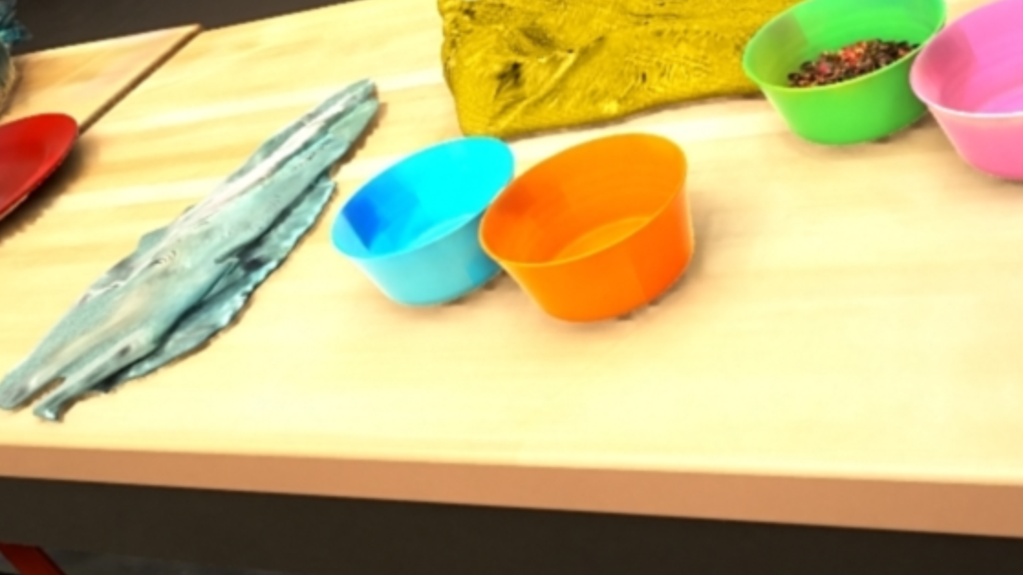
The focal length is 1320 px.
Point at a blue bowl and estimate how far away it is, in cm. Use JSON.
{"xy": [425, 231], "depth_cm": 83.5}
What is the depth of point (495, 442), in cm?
63.7
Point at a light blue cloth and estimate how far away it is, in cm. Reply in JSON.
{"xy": [251, 242], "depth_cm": 92.0}
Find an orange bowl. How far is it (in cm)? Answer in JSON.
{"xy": [595, 253], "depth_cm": 64.9}
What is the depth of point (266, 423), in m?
0.729
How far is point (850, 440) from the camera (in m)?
0.548
